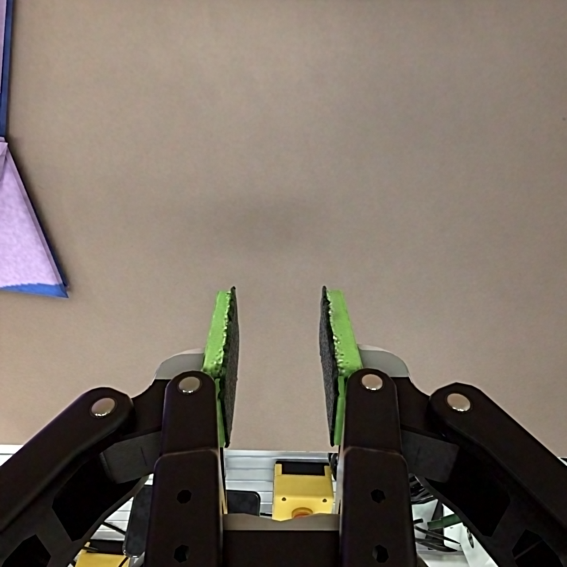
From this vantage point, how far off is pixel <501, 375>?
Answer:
approximately 280 mm
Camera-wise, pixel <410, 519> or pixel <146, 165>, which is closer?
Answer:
pixel <410, 519>
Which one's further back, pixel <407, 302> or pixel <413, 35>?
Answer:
pixel <407, 302>
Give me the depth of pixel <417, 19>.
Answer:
approximately 175 mm
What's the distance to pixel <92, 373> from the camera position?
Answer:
approximately 279 mm
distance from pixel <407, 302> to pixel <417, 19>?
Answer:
approximately 146 mm
